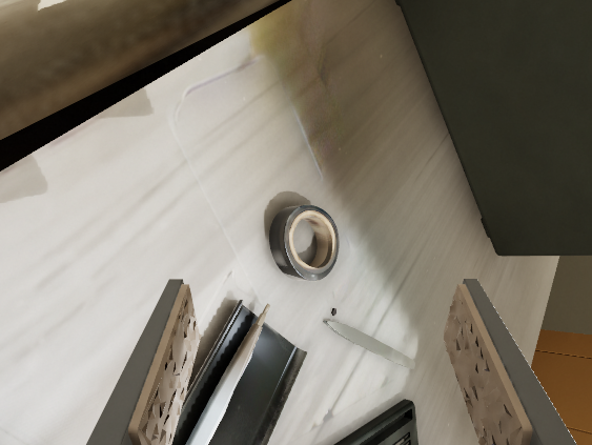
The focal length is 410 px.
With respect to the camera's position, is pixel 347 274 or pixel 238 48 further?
pixel 347 274

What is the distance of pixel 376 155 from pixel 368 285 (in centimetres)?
11.2

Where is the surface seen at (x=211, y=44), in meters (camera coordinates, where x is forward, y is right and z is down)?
(1.129, -0.230, -0.487)

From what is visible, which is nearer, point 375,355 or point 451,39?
point 375,355

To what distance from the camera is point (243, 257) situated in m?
0.25

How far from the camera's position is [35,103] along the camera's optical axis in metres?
0.62

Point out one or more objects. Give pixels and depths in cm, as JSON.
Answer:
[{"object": "black tape roll", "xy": [282, 253], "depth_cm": 26.0}]

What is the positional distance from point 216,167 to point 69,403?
0.14m

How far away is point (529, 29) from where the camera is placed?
0.34 meters

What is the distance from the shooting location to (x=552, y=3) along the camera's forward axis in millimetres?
317

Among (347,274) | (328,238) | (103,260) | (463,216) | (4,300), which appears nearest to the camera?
(4,300)

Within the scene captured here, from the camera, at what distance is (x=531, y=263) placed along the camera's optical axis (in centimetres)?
61.1

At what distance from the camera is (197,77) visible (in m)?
0.24

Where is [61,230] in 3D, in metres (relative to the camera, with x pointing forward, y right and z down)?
(0.187, -0.104, 0.004)

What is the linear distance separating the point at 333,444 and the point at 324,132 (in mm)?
226

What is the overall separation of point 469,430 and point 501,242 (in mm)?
212

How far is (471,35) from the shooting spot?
364mm

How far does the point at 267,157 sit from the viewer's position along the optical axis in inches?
10.71
